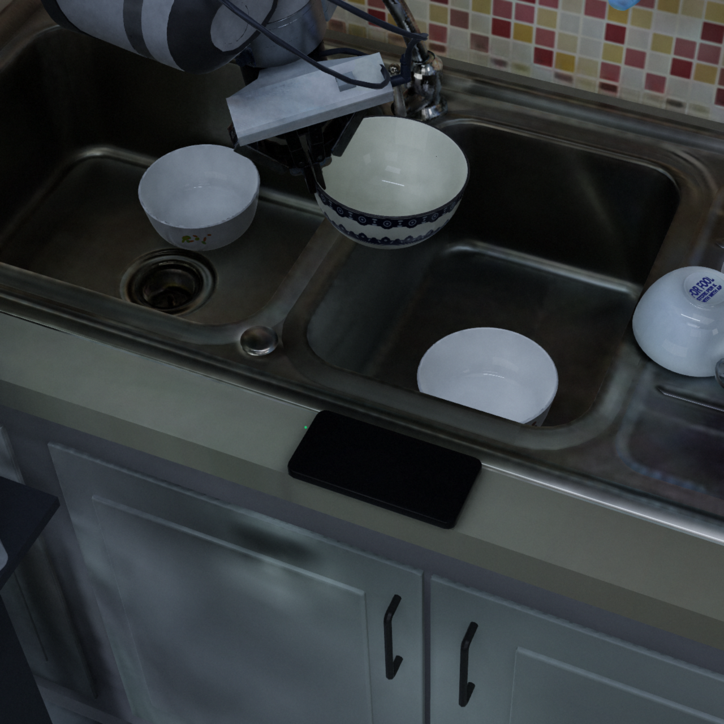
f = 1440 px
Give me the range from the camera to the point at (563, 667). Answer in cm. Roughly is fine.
130 cm
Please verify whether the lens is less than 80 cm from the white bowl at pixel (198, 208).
no
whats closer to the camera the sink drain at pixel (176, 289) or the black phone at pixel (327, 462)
the black phone
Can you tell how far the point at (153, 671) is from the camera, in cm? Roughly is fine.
168 cm
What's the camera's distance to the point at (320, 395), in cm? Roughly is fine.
129 cm
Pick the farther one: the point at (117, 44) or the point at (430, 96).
the point at (430, 96)
